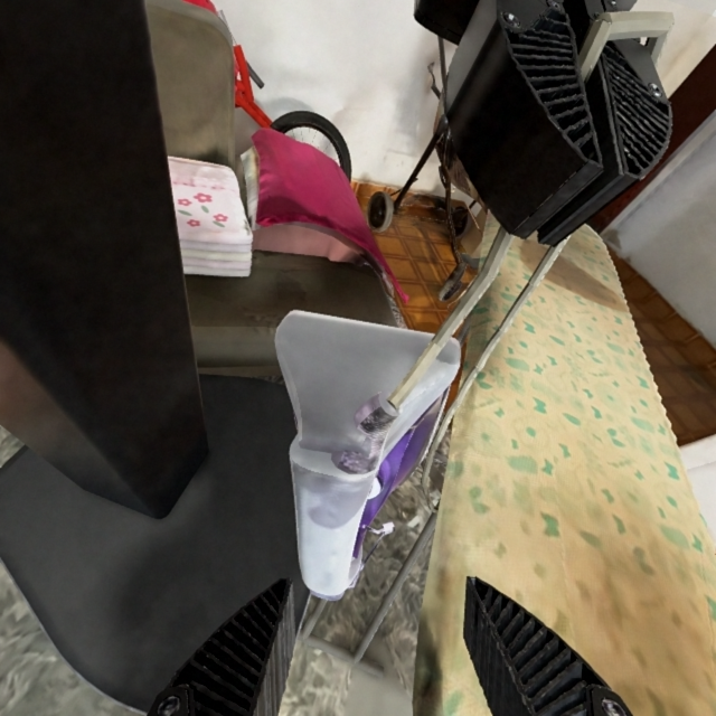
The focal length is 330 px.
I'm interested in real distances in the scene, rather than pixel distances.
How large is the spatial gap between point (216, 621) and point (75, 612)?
0.660ft

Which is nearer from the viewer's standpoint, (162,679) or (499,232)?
(499,232)

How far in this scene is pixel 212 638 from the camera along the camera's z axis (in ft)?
0.34

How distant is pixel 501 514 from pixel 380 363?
0.580 ft

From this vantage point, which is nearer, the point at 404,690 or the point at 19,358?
the point at 19,358

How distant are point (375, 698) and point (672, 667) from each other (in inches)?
30.30

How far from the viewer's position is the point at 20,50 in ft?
0.43

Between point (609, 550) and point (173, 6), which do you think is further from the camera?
point (173, 6)

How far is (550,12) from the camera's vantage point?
0.10 m

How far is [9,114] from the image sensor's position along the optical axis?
0.14m

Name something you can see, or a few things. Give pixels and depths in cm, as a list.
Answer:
- bent tube [656, 33]: 10.2 cm
- folded cloth [234, 255]: 80.8 cm
- red bicycle [245, 99]: 134.6 cm
- black baby stroller [448, 169]: 146.4 cm
- magenta cloth [324, 188]: 99.9 cm

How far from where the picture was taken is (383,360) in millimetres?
161

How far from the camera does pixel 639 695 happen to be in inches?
8.05

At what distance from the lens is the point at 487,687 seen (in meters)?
0.11

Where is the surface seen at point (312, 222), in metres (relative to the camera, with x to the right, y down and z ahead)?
(-0.121, -0.364, 0.873)

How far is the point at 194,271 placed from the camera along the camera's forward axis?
32.09 inches

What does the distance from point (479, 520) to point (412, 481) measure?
2.839 ft

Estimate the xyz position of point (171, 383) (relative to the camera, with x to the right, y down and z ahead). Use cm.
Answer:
(-21.7, 2.9, 37.8)
